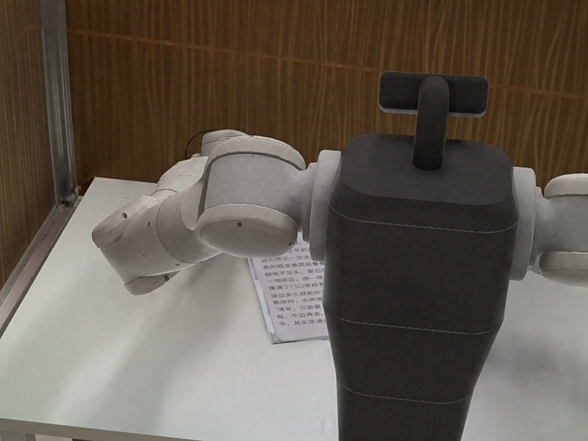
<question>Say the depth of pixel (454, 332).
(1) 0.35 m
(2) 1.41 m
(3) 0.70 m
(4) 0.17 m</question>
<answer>(2) 1.41 m</answer>
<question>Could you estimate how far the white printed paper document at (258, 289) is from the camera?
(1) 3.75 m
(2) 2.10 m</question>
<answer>(2) 2.10 m</answer>
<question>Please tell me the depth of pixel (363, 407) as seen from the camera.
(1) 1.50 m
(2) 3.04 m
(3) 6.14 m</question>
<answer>(1) 1.50 m</answer>
